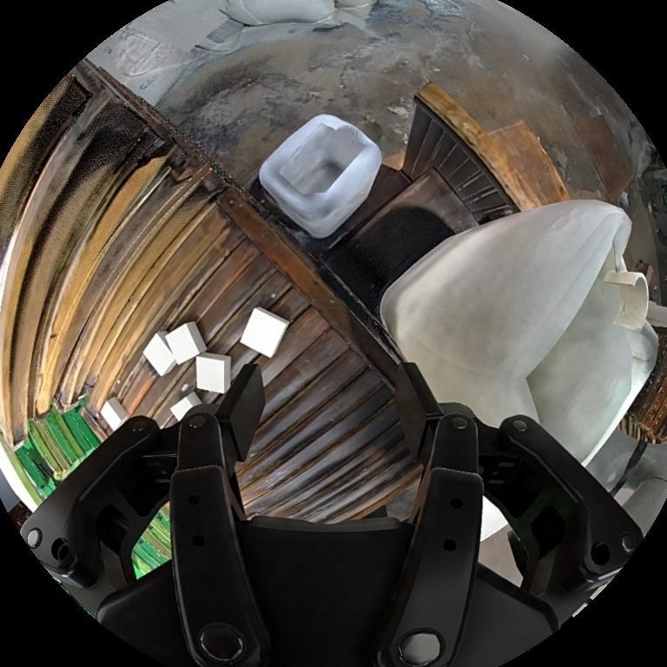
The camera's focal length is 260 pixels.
Q: Is the white block at (267, 340) less than 160 millimetres away from where the picture was taken?
(A) No
(B) Yes
A: A
Q: How far is the white container at (333, 168) from me, looking through this camera?
(A) 808 millimetres
(B) 383 millimetres
(C) 1709 millimetres
A: A
Q: From the camera, how far is point (97, 279)?
(A) 375 millimetres
(B) 237 millimetres
A: B
Q: Note to self: check how much farther point (136, 358) is from the camera than point (528, 225).
(A) 281 millimetres
(B) 180 millimetres
A: B
Q: What's the depth to point (524, 351)?
(A) 232 millimetres
(B) 123 millimetres
A: B
